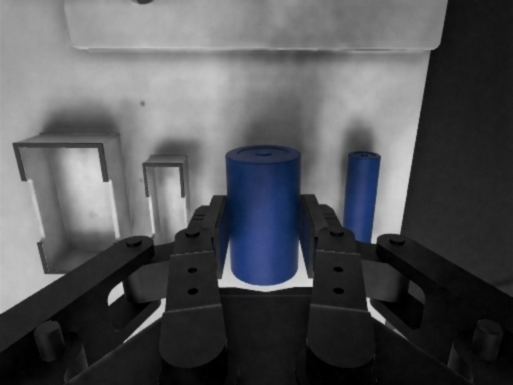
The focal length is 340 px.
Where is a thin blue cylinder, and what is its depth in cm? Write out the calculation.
Location: (363, 216)
Edge pixels: (344, 194), (375, 198)
Apparent size = √((375 − 344)² + (198 − 194)²) = 31 px
True size ≈ 1.4 cm
Depth = focal length × true size ÷ apparent size = 340 × 1.4 ÷ 31 = 15.4 cm
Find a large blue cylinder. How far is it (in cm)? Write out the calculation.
Location: (276, 212)
Edge pixels: (263, 145), (263, 285)
Apparent size = 285 − 145 = 140 px
True size ≈ 6.4 cm
Depth = focal length × true size ÷ apparent size = 340 × 6.4 ÷ 140 = 15.5 cm
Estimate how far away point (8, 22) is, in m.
0.15
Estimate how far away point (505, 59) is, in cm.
15.8
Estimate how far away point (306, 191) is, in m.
0.17
